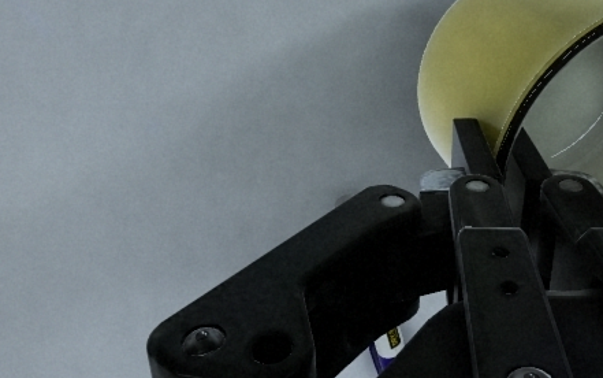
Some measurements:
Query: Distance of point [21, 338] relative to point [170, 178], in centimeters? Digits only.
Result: 10.9
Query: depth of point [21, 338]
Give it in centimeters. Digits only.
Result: 31.3
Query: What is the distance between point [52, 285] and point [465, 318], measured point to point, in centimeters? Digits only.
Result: 25.1
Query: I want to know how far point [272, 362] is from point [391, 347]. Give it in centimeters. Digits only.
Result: 23.6
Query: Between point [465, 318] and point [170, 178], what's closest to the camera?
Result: point [465, 318]
